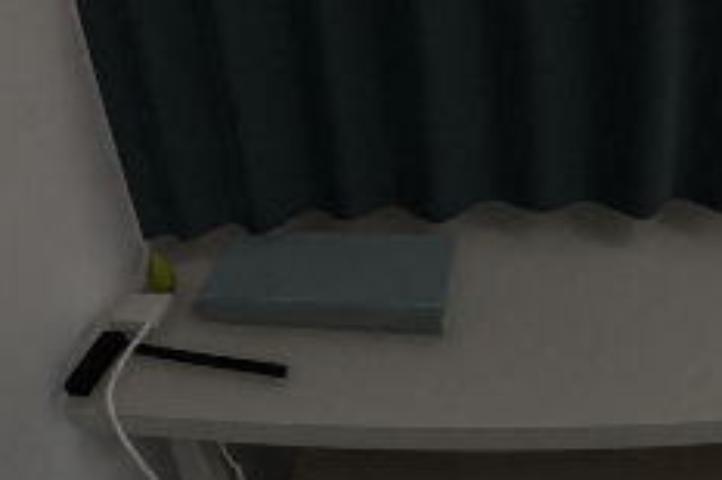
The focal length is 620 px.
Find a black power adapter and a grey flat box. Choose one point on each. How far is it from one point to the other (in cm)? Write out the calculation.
Black power adapter: pixel (94, 370), depth ≈ 47.5 cm
Grey flat box: pixel (426, 286), depth ≈ 46.2 cm
Difference in the image plane ≈ 26.8 cm
Depth difference = 47.5 - 46.2 = 1.3 cm
Distance = sqrt(difference in the image plane^2 + depth difference^2) = sqrt(26.8^2 + 1.3^2) = 26.8 cm
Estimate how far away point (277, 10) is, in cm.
48.8
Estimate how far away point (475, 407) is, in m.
0.392
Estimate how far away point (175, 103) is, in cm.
51.9
